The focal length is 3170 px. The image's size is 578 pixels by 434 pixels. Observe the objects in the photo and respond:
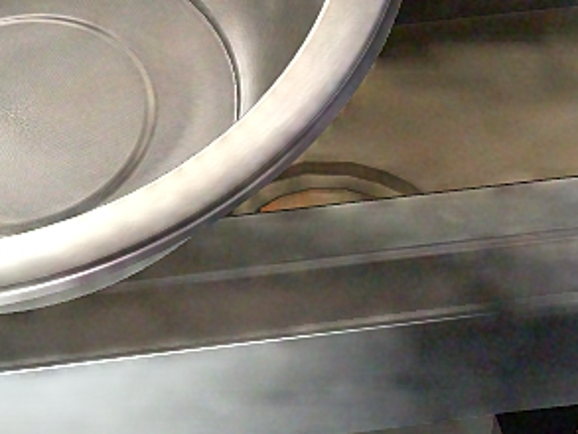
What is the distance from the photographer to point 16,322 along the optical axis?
112.5cm

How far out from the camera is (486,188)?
120.5 cm

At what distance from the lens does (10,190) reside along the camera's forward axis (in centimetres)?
112.8

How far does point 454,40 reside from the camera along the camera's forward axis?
60.54 inches

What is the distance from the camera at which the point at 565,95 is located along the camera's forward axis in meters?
1.516

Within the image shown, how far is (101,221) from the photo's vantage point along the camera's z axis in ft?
3.238

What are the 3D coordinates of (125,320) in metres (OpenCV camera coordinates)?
(-0.058, 0.037, 1.130)

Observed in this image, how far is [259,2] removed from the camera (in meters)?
1.147

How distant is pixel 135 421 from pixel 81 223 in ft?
0.562

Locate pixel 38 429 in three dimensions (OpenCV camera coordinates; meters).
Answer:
(-0.090, 0.076, 1.134)

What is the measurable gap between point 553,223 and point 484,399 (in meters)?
0.071

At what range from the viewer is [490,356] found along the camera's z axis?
3.818 ft

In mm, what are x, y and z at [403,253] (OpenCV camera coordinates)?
(42, 13, 1168)

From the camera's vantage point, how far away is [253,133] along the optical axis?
1001mm

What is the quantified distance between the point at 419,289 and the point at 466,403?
2.15 inches
